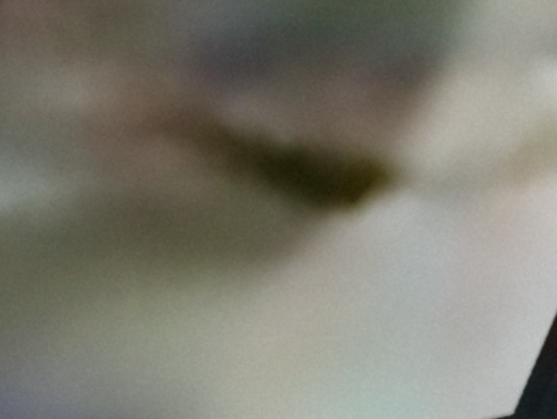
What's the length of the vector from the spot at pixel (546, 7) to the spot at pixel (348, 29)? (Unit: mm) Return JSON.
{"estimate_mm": 28}
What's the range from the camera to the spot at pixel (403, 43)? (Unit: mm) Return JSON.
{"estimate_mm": 333}
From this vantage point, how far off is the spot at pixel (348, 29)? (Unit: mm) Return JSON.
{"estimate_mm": 333}
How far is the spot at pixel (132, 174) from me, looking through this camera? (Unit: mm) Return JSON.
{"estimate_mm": 329}
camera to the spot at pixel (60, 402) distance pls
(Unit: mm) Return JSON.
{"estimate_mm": 324}
